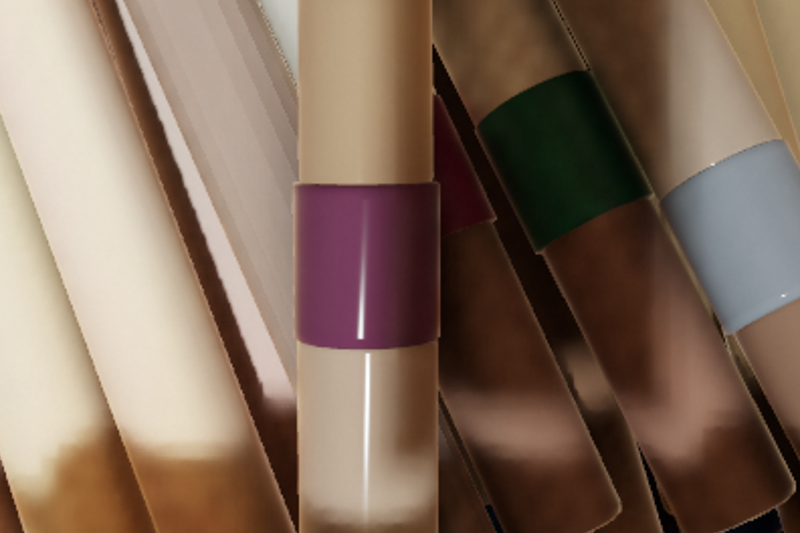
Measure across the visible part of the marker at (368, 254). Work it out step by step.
Real size: about 1.1 cm
Endpoints: (292, 254), (440, 254)
Size in pixels = 440 - 292 = 148 px
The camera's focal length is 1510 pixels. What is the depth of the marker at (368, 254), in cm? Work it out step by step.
Depth = focal length * real size / size in pixels = 1510 * 1.1 / 148 = 11.2 cm
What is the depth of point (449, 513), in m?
0.120
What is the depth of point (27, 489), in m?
0.124
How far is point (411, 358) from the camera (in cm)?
10.9
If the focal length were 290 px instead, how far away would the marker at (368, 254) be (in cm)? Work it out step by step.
Depth = focal length * real size / size in pixels = 290 * 1.1 / 148 = 2.2 cm
